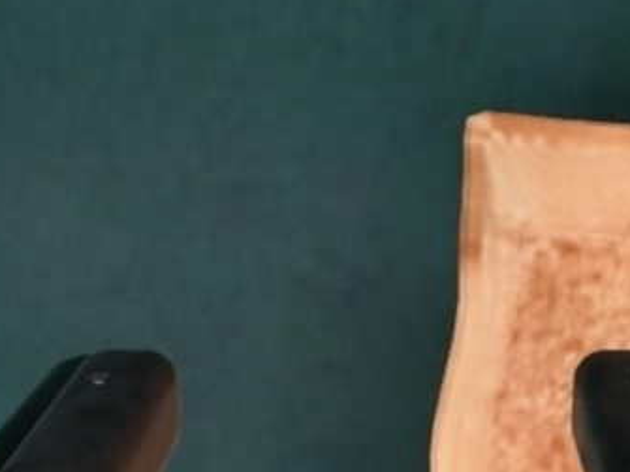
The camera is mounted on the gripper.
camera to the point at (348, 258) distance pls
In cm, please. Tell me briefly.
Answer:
The point at (348, 258) appears at a camera distance of 23.9 cm.
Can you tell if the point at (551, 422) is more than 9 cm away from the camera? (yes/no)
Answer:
Yes
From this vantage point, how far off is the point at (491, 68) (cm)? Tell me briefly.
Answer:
The point at (491, 68) is at a depth of 22.8 cm.
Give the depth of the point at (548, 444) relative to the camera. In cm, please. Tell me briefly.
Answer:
The z-distance from the camera to the point at (548, 444) is 18.6 cm.
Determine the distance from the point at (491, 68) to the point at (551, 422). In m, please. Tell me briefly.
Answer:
The distance of the point at (491, 68) from the point at (551, 422) is about 0.072 m.
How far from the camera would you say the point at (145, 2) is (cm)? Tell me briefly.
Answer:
The camera sees the point at (145, 2) at a depth of 23.0 cm.
